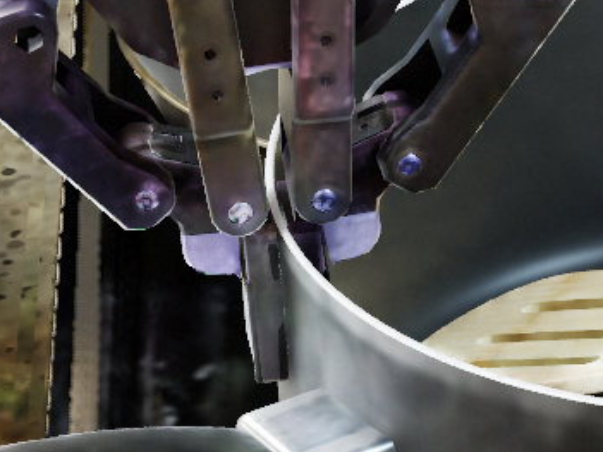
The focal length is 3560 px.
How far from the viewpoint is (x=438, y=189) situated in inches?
33.21

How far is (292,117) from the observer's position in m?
0.711

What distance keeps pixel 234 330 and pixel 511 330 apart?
12.7 centimetres

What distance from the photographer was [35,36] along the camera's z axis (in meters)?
0.699

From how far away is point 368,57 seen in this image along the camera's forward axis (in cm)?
80.7

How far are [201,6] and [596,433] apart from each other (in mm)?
113

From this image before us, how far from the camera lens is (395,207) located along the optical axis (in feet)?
2.737

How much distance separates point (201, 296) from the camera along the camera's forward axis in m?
0.952

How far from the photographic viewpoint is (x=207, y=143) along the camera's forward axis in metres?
0.711

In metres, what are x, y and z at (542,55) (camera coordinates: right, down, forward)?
(0.057, -0.040, 0.842)

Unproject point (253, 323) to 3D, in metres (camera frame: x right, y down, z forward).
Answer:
(-0.010, 0.020, 0.738)

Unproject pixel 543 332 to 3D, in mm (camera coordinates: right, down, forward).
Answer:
(56, 25, 819)

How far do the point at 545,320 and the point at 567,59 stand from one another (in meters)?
0.065

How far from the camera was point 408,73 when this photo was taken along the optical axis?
0.735 m

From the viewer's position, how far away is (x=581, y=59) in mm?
847
